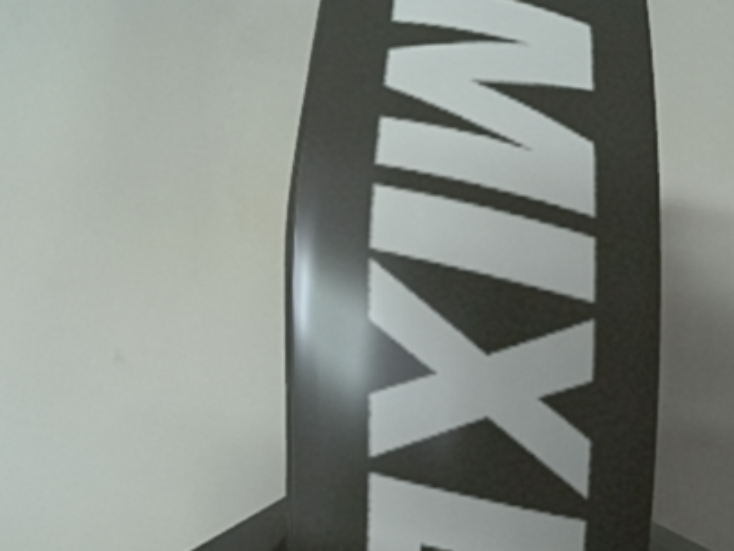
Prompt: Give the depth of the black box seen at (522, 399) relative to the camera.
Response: 7.2 centimeters

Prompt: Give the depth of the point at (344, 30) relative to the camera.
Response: 7.9 centimeters

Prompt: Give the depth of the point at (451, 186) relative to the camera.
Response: 7.5 centimeters

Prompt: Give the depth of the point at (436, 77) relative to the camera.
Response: 7.7 centimeters

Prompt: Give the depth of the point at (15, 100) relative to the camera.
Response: 22.0 centimeters

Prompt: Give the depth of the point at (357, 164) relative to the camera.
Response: 7.7 centimeters

